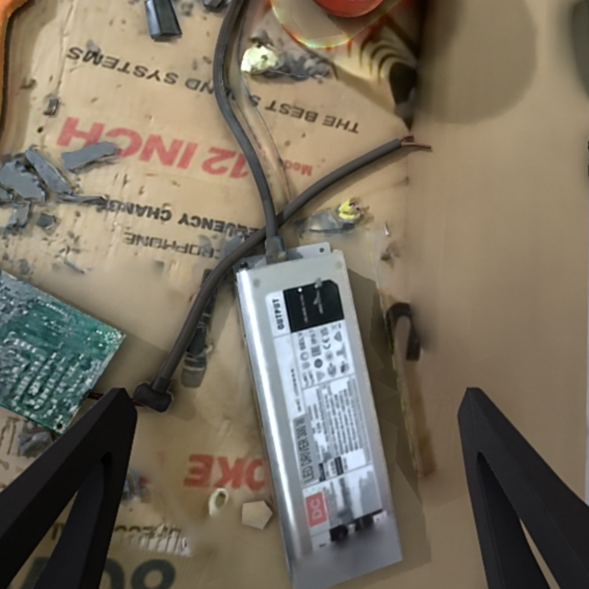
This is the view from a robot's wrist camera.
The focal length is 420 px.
From where the picture was taken, the green circuit board at (45,365) is about 27.9 centimeters away.
Relative to the camera, the spot at (96,427) sits at a depth of 10.1 centimeters.
The range from the camera to the spot at (429,481) is 34.7 centimeters.
Looking at the spot at (484,509) and the silver power supply at (344,507), the one further back is the silver power supply at (344,507).
The distance between the camera and the spot at (516,333) comes out to 36.7 centimeters.
The spot at (404,135) and the green circuit board at (45,365) sit about 31.9 centimeters from each other.
The spot at (404,135) appears at a camera distance of 35.1 centimeters.
By my estimate, the spot at (318,108) is 34.6 centimeters from the camera.
